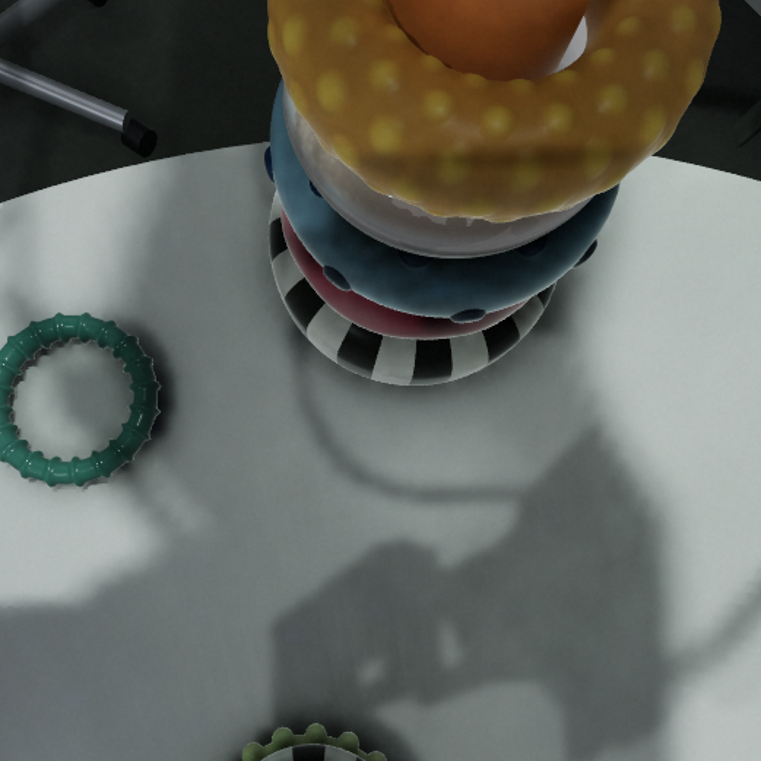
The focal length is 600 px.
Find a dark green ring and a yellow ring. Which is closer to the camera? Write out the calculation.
Dark green ring: at (2, 377), depth ≈ 21.0 cm
Yellow ring: at (620, 78), depth ≈ 10.5 cm
Compare the depths: 10.5 < 21.0
Closer to the camera: yellow ring
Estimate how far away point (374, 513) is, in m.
0.215
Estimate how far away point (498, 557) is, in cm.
21.4
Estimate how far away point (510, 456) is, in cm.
21.9
